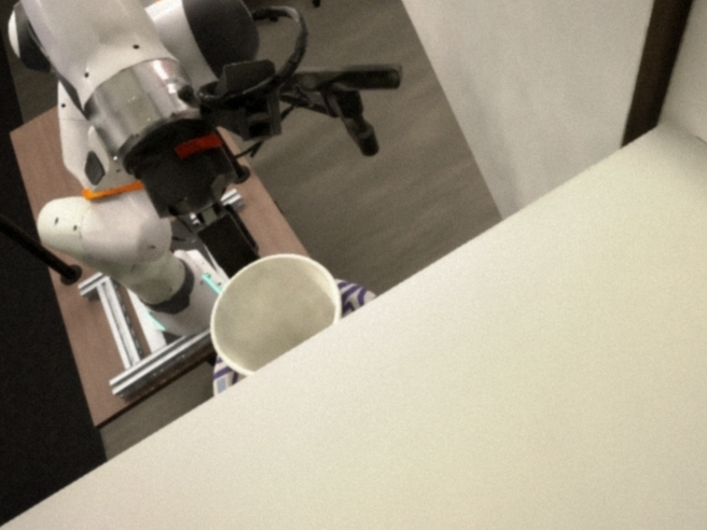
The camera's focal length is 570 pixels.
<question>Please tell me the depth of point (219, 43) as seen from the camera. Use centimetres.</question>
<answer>I'd estimate 52.6 centimetres.</answer>
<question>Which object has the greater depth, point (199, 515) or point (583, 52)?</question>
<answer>Point (583, 52) is further away.</answer>
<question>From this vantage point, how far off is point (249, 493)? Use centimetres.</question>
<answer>19.0 centimetres.</answer>
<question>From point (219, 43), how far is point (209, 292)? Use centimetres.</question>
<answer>It's about 79.9 centimetres.</answer>
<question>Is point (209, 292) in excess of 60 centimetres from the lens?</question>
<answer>Yes</answer>
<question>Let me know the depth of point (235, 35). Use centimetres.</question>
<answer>52.9 centimetres, roughly.</answer>
